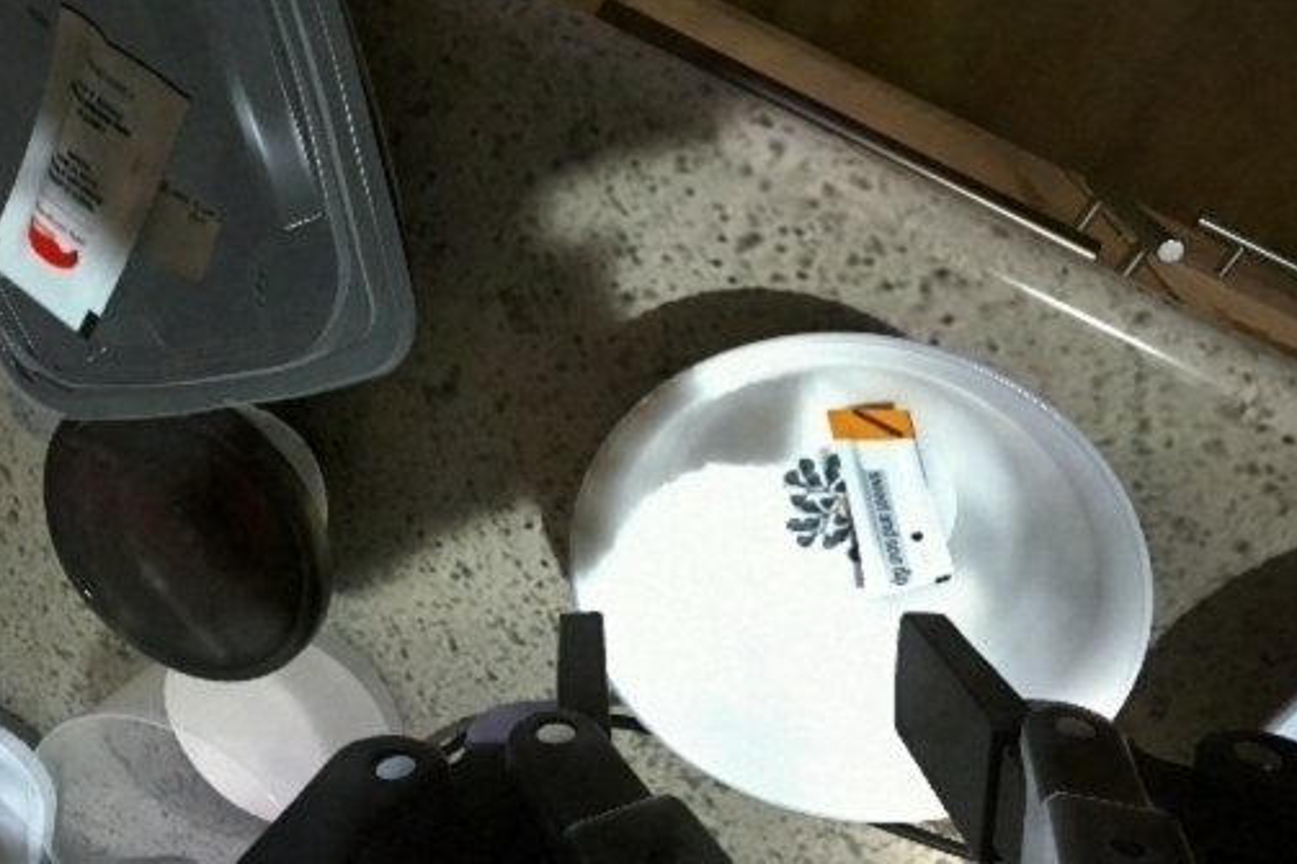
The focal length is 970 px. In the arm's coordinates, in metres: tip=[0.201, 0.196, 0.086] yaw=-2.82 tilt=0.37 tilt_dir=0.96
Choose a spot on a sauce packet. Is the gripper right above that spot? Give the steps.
Sauce packet: at (888, 501)
Where the gripper would land: (808, 380)
Error right in the picture ≈ 0.027 m
Error up in the picture ≈ -0.035 m
Picture right, in the arm's axes = (cos(yaw), sin(yaw)) = (cos(-2.82), sin(-2.82)) = (-0.949, -0.316)
Picture up, in the arm's axes = (-sin(yaw), cos(yaw)) = (0.316, -0.949)
Move = error right × picture right + error up × picture up = 0.027 × (-0.949, -0.316) + (-0.035) × (0.316, -0.949) = (-0.037, 0.025) m
Target = tip + move = (0.201, 0.196) + (-0.037, 0.025) = (0.164, 0.221) m
Distance to move = √((-0.037)² + 0.025²) = 0.045 m
Lined up (within 0.02 m)? 0.045 ≥ 0.02, so no
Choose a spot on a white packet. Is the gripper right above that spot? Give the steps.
White packet: at (60, 207)
Where the gripper would land: (808, 380)
Error right in the picture ≈ -0.202 m
Error up in the picture ≈ 0.049 m
Picture right, in the arm's axes = (cos(yaw), sin(yaw)) = (cos(-2.82), sin(-2.82)) = (-0.949, -0.316)
Picture up, in the arm's axes = (-sin(yaw), cos(yaw)) = (0.316, -0.949)
Move = error right × picture right + error up × picture up = -0.202 × (-0.949, -0.316) + 0.049 × (0.316, -0.949) = (0.207, 0.017) m
Target = tip + move = (0.201, 0.196) + (0.207, 0.017) = (0.408, 0.213) m
Distance to move = √(0.207² + 0.017²) = 0.208 m
Lined up (within 0.02 m)? 0.208 ≥ 0.02, so no
